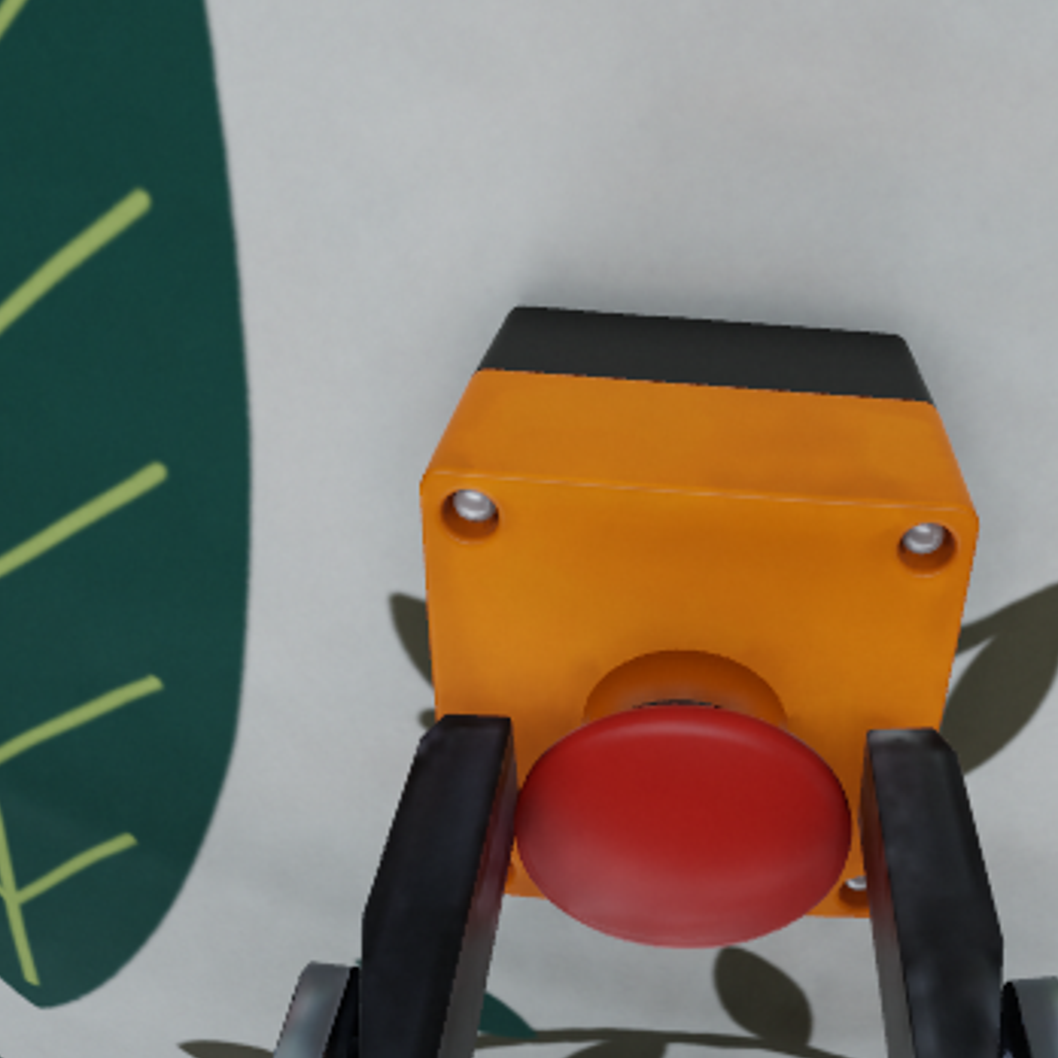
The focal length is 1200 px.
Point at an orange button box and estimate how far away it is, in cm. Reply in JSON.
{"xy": [807, 478], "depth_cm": 15.2}
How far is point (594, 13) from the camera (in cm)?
18.5
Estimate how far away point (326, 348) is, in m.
0.21
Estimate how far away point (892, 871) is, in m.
0.12
